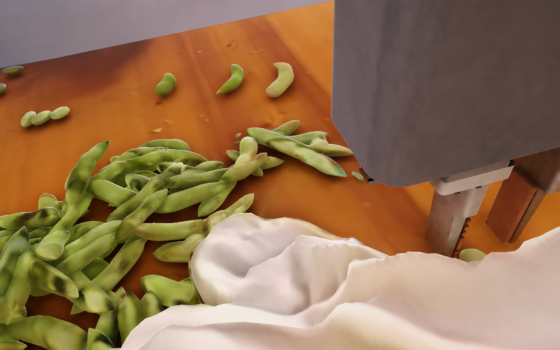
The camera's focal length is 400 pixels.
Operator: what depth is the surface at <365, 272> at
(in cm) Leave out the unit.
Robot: 11.7
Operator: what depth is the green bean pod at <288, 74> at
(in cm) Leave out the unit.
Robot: 32.7
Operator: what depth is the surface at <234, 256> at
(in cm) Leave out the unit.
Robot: 19.3
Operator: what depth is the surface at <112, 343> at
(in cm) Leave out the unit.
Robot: 17.2
